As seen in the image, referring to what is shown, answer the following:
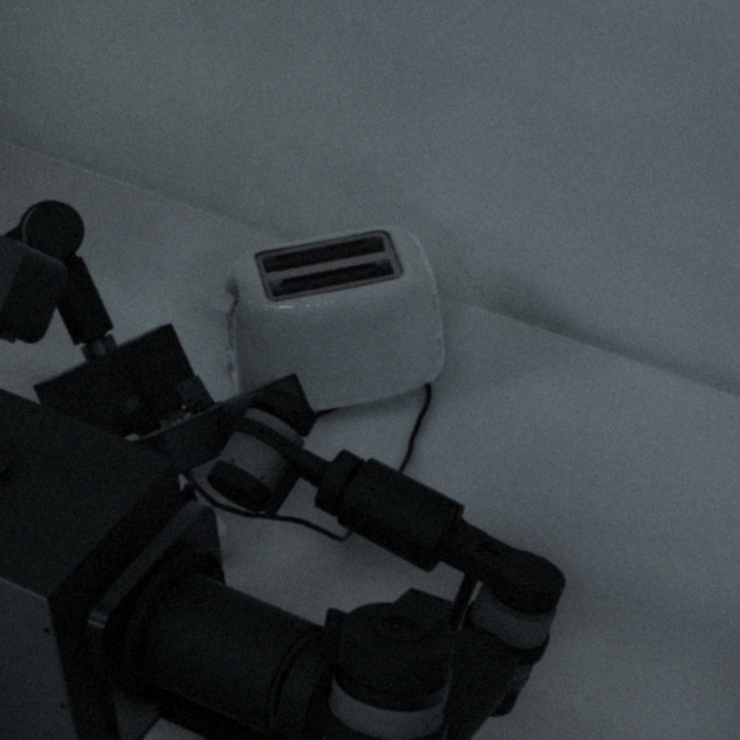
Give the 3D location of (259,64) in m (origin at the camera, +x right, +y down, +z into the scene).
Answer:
(-0.128, -0.355, 2.688)

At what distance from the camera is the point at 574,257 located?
102.80 inches

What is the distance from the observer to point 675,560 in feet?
7.936

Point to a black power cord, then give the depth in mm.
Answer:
(319, 528), 2388 mm

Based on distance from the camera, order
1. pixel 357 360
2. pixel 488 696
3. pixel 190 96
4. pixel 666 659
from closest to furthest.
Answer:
pixel 488 696 → pixel 666 659 → pixel 357 360 → pixel 190 96

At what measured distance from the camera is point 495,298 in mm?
2722

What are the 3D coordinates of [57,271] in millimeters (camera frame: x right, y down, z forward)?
(-240, -76, 1774)

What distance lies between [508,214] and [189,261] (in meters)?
0.430

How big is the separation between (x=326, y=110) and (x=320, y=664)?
1.067 meters

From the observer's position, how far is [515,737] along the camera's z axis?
7.404 ft

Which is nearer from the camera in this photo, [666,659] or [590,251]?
[666,659]

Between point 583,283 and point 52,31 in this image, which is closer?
point 583,283

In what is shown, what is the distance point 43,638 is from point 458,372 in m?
0.966

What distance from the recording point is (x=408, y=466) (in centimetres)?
254.2

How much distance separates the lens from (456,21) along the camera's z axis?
2487 mm

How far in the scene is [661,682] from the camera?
2298 mm

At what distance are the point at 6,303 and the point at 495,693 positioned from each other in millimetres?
525

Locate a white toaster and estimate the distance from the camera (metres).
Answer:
(357, 289), 2.516 metres

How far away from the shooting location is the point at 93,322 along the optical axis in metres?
2.442
